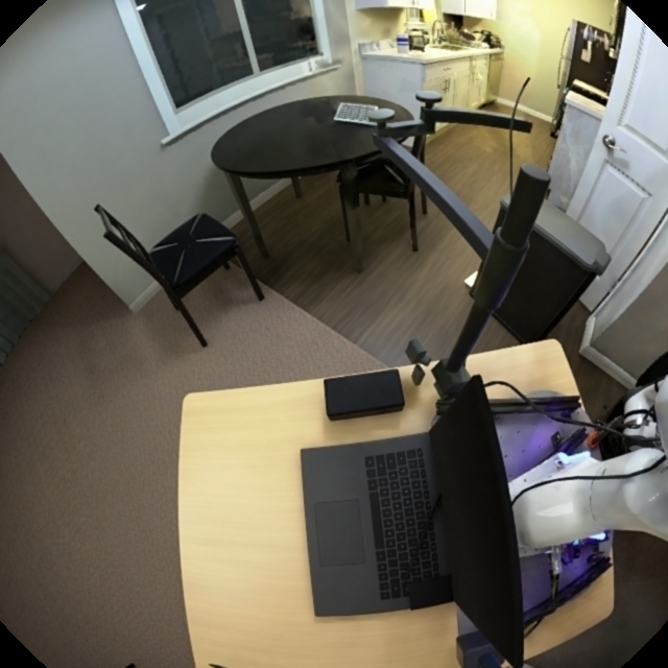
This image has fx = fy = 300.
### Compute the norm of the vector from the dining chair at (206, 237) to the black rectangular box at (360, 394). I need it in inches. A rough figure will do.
about 46 inches

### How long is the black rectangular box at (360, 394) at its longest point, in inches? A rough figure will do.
about 6 inches

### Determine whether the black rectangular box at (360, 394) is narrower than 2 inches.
nope

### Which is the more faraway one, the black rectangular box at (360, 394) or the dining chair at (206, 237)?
the dining chair

